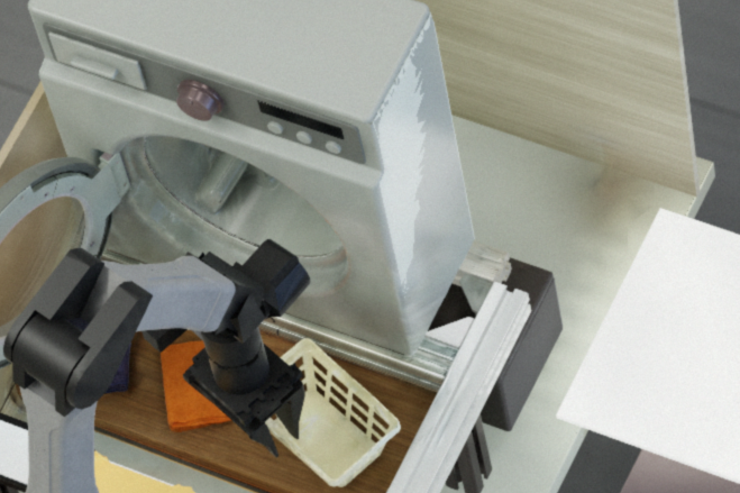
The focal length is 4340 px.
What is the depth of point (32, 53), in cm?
588.0
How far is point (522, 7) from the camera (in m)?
4.565
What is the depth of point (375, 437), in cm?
450.9
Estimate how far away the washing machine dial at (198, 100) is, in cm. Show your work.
Actual span ≈ 4.8 cm
Edges: (177, 90), (221, 111)
Span in the image = √((221 − 177)² + (111 − 90)²) = 49 px
Depth = focal length × actual span / span in the image = 4340 × 4.8 / 49 = 425.1 cm
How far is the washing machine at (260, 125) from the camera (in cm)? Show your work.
Actual span ≈ 47.3 cm
Edges: (41, 47), (466, 198)
Span in the image = √((466 − 41)² + (198 − 47)²) = 451 px
Depth = focal length × actual span / span in the image = 4340 × 47.3 / 451 = 455.2 cm
